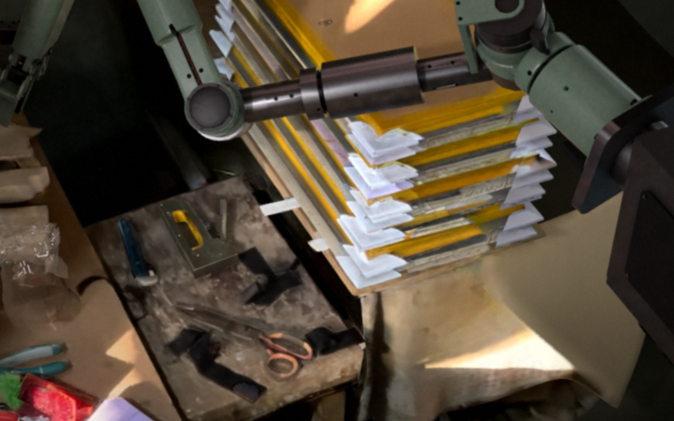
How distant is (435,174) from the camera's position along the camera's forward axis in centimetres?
244.9

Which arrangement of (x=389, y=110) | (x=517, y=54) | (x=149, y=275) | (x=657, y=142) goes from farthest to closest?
1. (x=149, y=275)
2. (x=389, y=110)
3. (x=517, y=54)
4. (x=657, y=142)

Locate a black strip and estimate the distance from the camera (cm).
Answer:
(256, 297), 261.8 cm

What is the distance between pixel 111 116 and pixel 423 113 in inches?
40.09

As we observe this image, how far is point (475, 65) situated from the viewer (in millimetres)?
2258

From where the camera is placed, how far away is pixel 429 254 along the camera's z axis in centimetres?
256.7

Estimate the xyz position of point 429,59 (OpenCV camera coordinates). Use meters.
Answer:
(0.116, -0.188, 2.294)

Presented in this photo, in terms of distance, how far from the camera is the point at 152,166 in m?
3.170

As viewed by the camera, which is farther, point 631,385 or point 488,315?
point 631,385

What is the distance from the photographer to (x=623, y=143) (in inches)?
82.56

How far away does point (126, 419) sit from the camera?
2.404 metres

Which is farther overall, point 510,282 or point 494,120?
point 510,282

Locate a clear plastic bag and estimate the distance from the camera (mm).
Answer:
(41, 291), 2424 mm

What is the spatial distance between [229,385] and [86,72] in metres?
1.027

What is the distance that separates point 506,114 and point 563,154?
57.9 cm

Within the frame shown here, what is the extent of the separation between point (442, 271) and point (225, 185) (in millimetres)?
387

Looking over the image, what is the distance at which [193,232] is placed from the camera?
2.720 meters

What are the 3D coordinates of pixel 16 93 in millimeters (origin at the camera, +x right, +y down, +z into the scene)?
(-407, -148, 2357)

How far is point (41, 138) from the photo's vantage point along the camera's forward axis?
10.690ft
